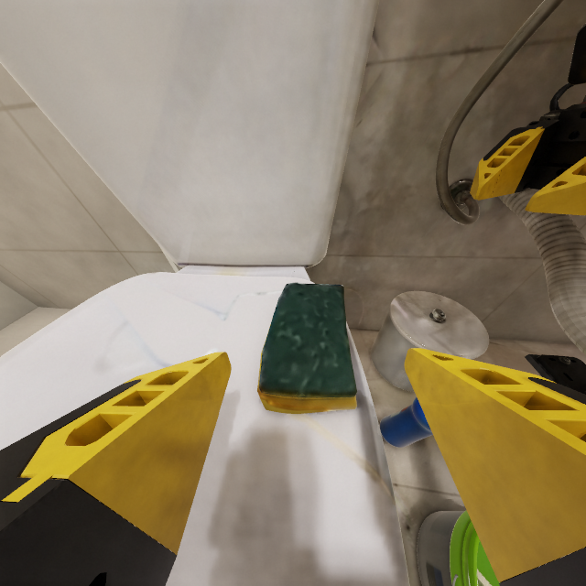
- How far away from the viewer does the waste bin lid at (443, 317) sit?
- That's 414 mm.
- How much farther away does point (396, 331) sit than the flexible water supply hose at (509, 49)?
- I'd say 250 mm.
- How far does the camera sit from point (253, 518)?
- It's about 95 mm away.
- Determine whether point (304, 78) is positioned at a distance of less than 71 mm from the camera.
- No.
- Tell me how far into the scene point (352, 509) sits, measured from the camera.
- It's 95 mm away.
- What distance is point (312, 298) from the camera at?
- About 170 mm from the camera.
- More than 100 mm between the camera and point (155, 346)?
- Yes.
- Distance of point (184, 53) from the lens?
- Estimated at 149 mm.
